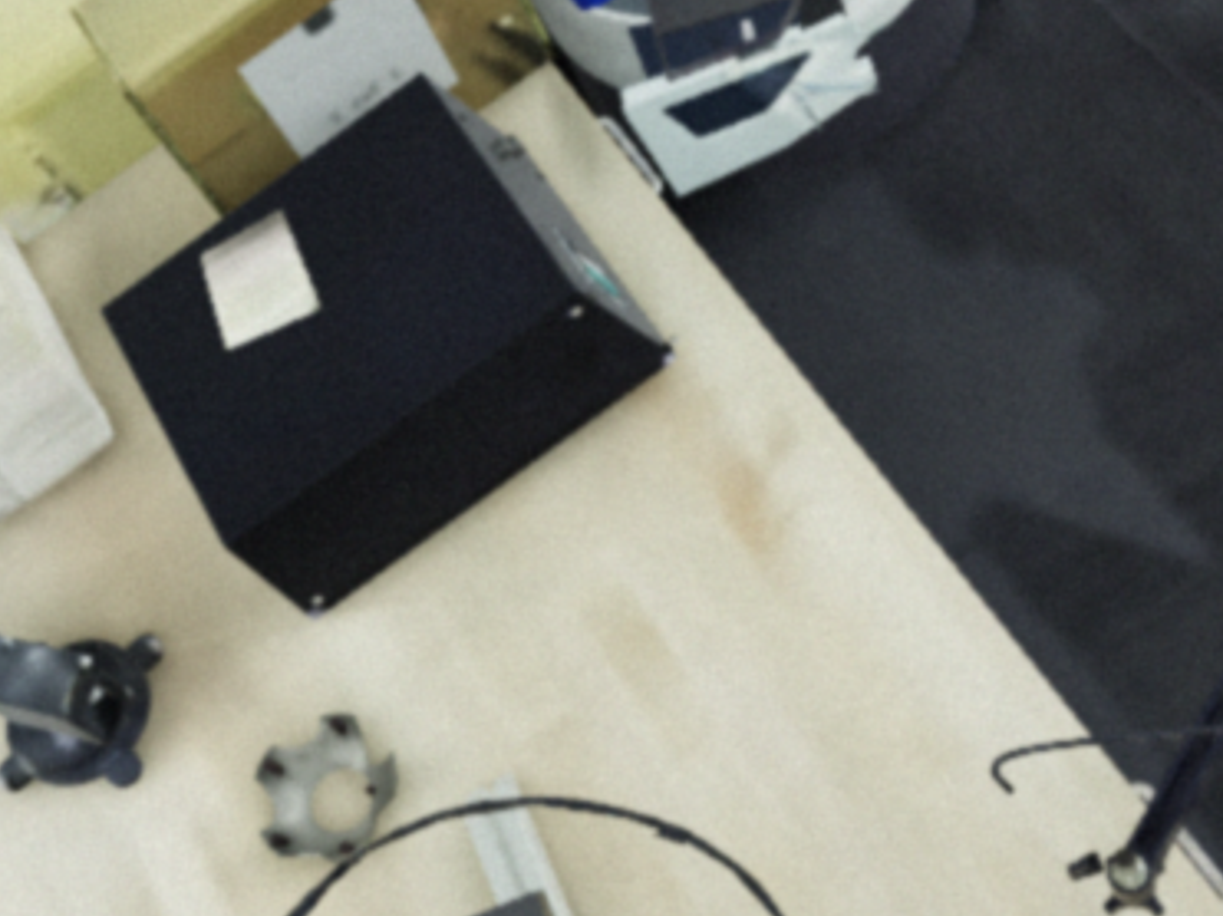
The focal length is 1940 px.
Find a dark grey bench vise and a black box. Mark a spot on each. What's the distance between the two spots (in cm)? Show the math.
Dark grey bench vise: at (97, 683), depth ≈ 146.2 cm
Black box: at (476, 314), depth ≈ 137.9 cm
Difference in the image plane ≈ 39.2 cm
Depth difference = 146.2 - 137.9 = 8.3 cm
Total distance = √(difference in the image plane² + depth difference²) = √(39.2² + 8.3²) = 40.1 cm
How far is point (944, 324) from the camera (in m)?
2.410
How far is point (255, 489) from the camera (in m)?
1.385
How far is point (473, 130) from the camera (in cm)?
148.1
